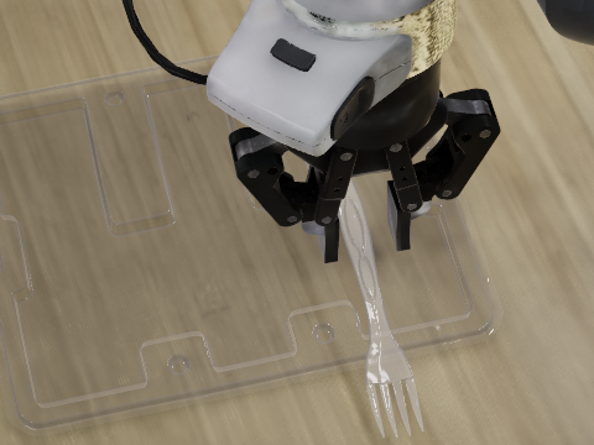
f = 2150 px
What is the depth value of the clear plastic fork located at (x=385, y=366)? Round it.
44 inches
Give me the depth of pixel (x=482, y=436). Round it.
44 inches
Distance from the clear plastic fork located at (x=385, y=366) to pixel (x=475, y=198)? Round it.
5 inches
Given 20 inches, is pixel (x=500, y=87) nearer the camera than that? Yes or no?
No
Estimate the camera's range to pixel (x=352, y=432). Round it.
44 inches
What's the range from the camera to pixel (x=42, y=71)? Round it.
50 inches
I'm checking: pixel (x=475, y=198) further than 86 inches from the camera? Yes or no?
No
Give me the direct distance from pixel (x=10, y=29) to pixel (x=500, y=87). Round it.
12 inches
